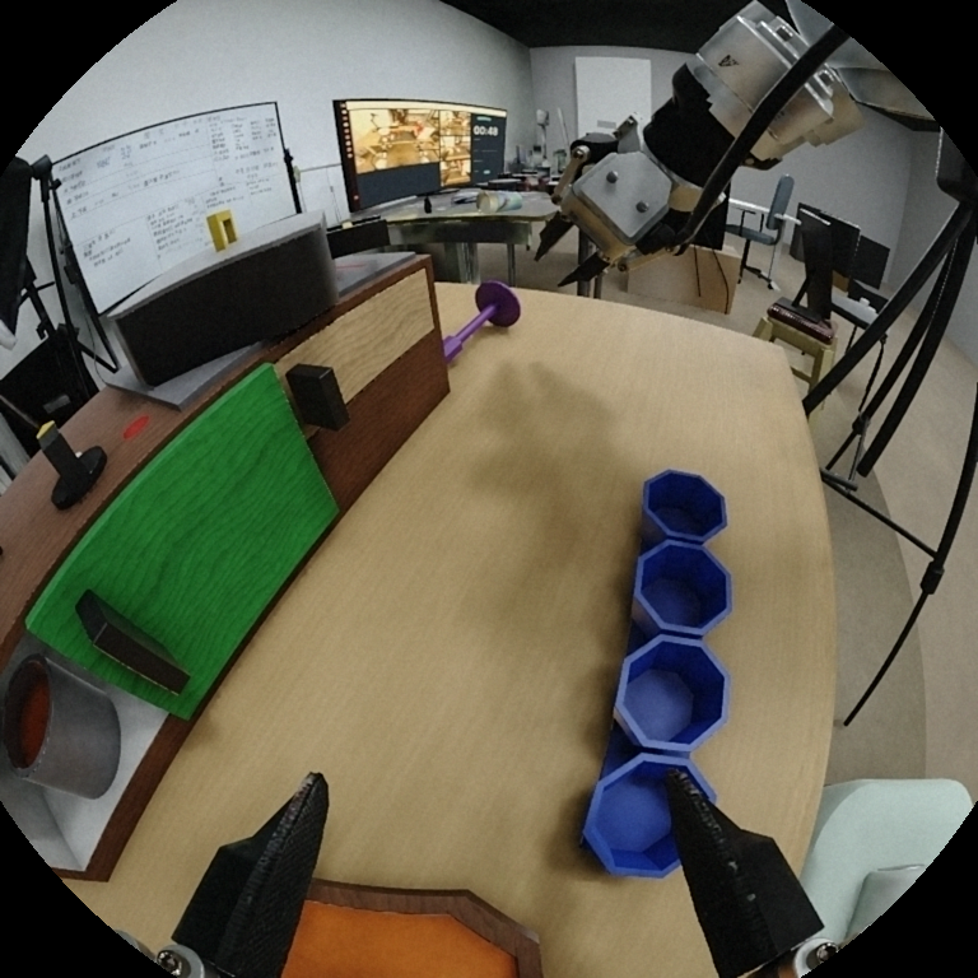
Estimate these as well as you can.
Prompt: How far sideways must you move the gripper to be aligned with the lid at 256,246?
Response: Left by 95 millimeters

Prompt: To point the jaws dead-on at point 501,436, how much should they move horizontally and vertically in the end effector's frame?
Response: Right by 6 millimeters; up by 73 millimeters

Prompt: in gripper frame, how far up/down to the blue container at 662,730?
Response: Down by 35 millimeters

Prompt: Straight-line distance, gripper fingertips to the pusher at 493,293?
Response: ~379 millimeters

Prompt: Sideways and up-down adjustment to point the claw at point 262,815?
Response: Left by 101 millimeters; down by 74 millimeters

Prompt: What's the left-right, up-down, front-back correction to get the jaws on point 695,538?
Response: Right by 95 millimeters; up by 33 millimeters; forward by 91 millimeters

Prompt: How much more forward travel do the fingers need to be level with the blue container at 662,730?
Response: ~41 millimeters

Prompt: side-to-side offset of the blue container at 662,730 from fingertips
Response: Right by 69 millimeters

